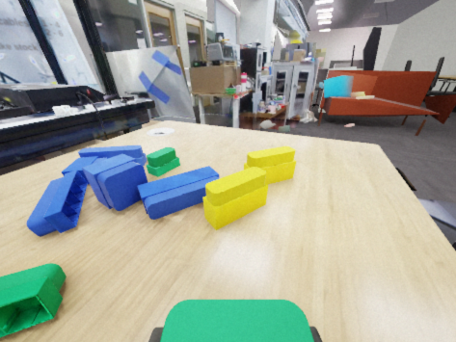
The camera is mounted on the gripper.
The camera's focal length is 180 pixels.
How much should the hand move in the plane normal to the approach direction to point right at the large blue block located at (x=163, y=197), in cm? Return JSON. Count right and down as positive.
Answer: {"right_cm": -9.7, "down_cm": -1.9}
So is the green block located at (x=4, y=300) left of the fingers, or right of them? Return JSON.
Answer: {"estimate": "left"}
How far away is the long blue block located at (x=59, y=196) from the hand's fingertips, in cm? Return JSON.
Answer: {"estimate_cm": 30.2}
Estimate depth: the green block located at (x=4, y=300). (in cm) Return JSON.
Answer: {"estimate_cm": 14.0}
